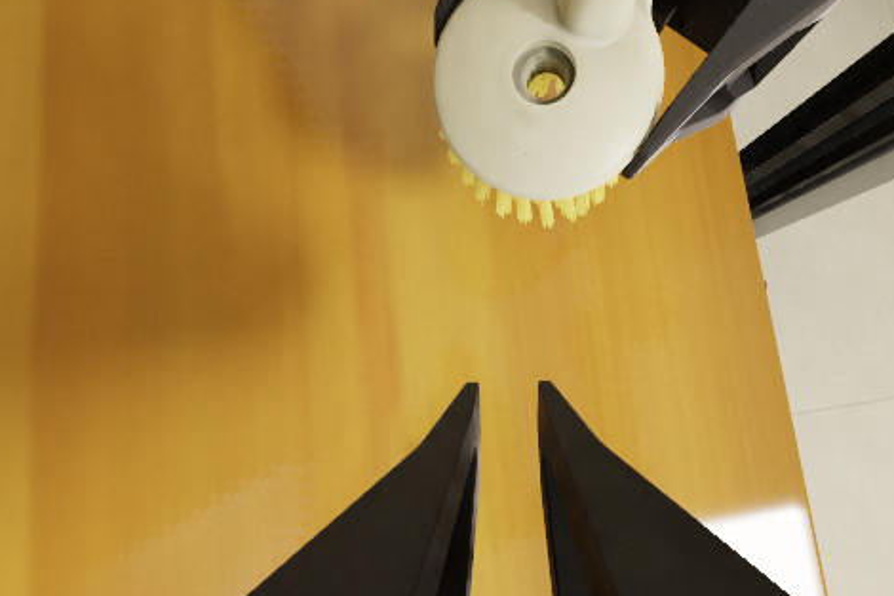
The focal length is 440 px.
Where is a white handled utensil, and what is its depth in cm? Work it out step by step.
Location: (516, 12)
Endpoints: (431, 79), (659, 79)
Size in the image = 659 - 431 = 228 px
True size ≈ 6.3 cm
Distance from the camera = focal length × true size / size in the image = 440 × 6.3 / 228 = 12.2 cm
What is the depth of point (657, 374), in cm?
23.3
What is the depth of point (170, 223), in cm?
21.5
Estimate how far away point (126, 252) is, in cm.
21.1
